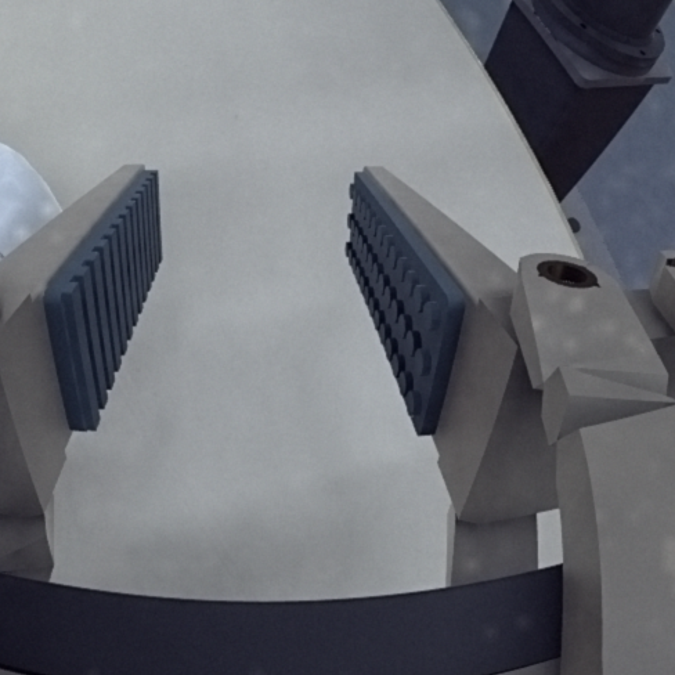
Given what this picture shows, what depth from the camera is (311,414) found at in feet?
0.48

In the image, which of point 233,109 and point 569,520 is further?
point 233,109

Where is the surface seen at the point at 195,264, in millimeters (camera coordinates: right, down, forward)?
(-43, -22, 153)

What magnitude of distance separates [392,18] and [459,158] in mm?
81

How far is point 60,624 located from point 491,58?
1.861 feet

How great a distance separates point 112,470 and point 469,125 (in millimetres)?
173

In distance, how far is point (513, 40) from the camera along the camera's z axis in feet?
1.41

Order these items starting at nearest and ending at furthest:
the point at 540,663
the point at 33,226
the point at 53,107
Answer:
the point at 540,663 → the point at 33,226 → the point at 53,107

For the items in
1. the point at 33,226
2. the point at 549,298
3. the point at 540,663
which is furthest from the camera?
the point at 33,226

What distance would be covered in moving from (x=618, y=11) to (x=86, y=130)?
407 mm

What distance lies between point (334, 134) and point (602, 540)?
0.18m

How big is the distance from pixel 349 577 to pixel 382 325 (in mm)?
88

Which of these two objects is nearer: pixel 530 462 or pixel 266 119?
pixel 530 462

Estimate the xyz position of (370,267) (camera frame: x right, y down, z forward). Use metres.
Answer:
(0.005, -0.011, 0.084)

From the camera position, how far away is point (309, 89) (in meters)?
0.18

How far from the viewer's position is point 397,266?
68 millimetres

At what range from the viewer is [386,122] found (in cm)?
18.3

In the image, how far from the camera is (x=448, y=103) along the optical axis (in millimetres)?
191

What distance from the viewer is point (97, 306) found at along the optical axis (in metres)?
0.06

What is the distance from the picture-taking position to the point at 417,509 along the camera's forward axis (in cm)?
14.2

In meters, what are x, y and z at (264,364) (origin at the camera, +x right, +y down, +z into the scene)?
(-0.020, 0.008, 0.148)

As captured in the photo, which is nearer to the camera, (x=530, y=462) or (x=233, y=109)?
(x=530, y=462)

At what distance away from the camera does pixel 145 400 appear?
13.9cm
